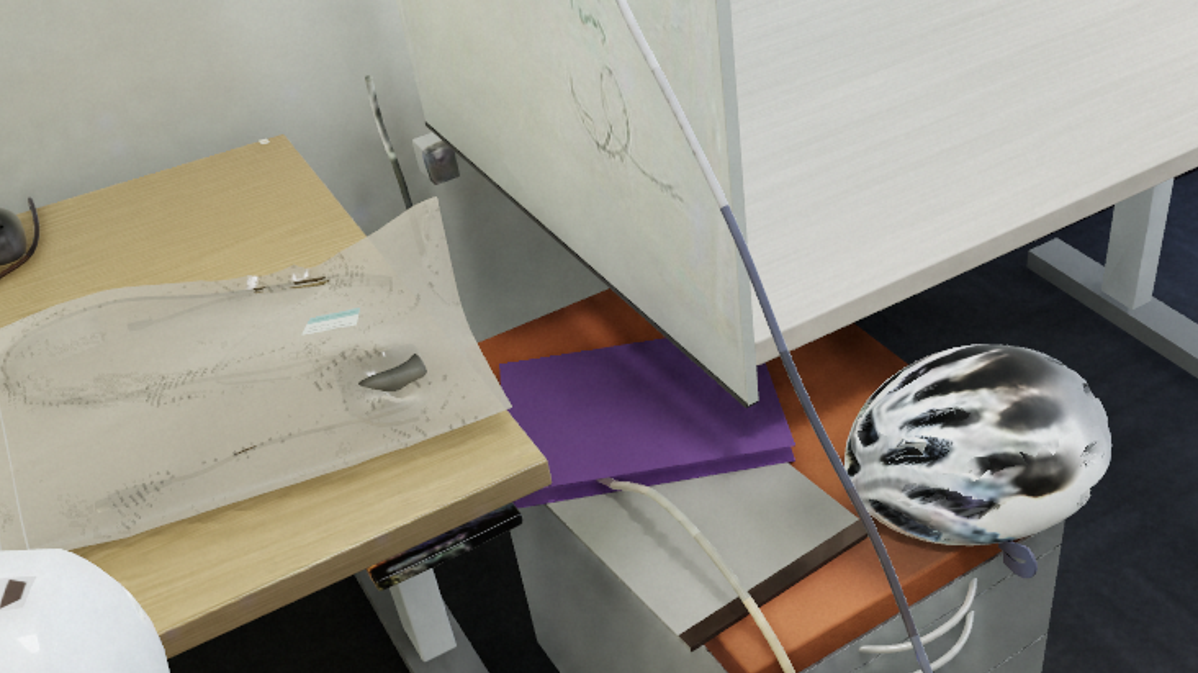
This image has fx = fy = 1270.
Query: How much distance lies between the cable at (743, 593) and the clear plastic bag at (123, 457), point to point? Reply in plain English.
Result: Around 0.534 m, point to point.
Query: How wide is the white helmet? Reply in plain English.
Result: That'd be about 0.225 m.
